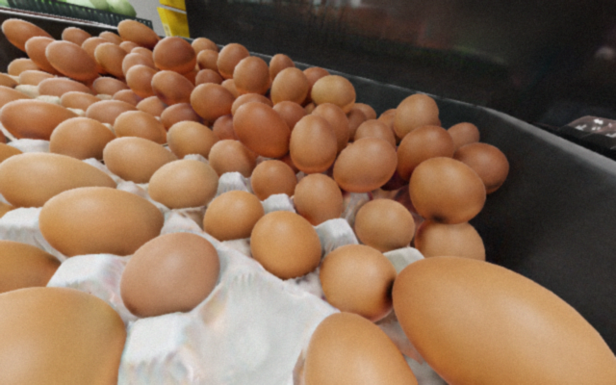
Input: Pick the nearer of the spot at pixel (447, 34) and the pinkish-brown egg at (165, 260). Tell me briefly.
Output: the pinkish-brown egg at (165, 260)
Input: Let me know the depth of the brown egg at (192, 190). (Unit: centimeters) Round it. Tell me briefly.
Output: Estimated at 14 cm.
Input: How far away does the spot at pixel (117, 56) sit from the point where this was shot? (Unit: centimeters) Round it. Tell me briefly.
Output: That's 27 cm.
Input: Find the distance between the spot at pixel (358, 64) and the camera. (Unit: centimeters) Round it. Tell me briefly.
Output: It's about 36 cm away.
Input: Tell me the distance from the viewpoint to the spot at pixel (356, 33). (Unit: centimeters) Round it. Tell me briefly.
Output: It's 34 cm away.
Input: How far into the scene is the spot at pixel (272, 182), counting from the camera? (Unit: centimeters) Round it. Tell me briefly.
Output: 16 cm.
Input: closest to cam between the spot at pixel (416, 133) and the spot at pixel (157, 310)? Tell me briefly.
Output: The closer one is the spot at pixel (157, 310).
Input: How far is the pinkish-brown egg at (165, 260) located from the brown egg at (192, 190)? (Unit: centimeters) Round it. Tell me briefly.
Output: That's roughly 7 cm.
